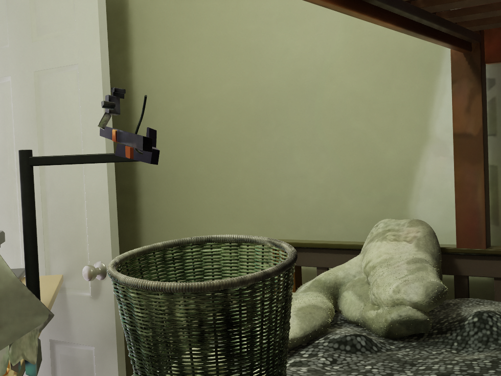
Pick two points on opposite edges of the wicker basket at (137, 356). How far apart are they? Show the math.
Physical size ~ 23.2 cm
Edge pixels: (118, 305), (292, 305)
Apparent size = 292 - 118 = 174 px
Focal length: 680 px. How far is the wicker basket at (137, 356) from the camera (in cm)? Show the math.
Distance = focal length * physical size / apparent size = 680 * 23.2 / 174 = 90.7 cm
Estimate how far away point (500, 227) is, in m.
1.796
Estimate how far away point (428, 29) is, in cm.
140.1
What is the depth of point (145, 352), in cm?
88.3
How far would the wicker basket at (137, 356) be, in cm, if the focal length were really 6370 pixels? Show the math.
Distance = focal length * physical size / apparent size = 6370 * 23.2 / 174 = 849.3 cm
